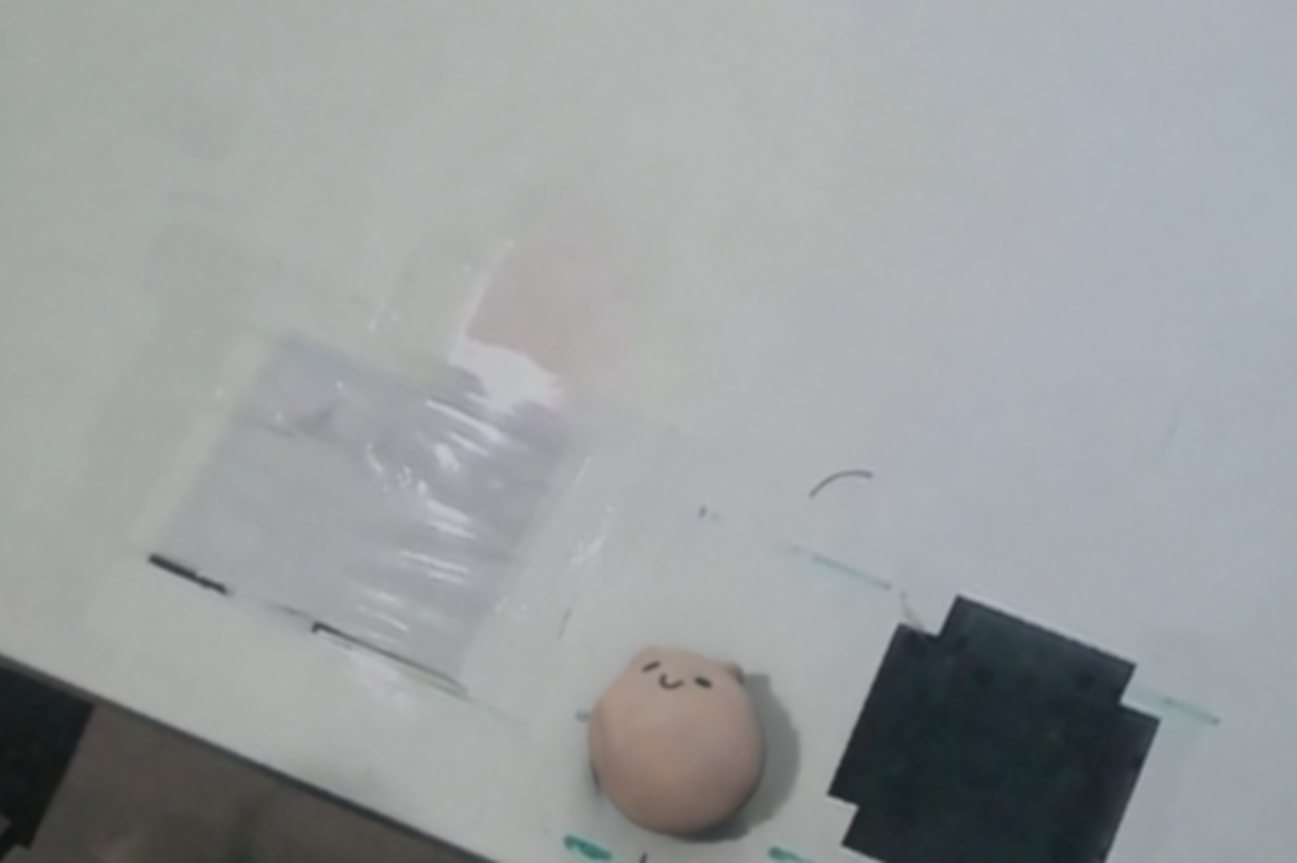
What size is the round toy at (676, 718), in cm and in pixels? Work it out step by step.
Actual size ≈ 9.7 cm
Edge pixels: (676, 647), (676, 834)
Apparent size = 834 - 647 = 187 px
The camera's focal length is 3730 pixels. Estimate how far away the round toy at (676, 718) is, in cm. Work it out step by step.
Distance = focal length · actual size / apparent size = 3730 · 9.7 / 187 = 193.5 cm
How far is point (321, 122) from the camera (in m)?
2.12
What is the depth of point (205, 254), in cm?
208.1
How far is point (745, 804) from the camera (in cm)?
194.4
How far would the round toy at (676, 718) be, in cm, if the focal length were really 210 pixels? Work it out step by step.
Distance = focal length · actual size / apparent size = 210 · 9.7 / 187 = 10.9 cm
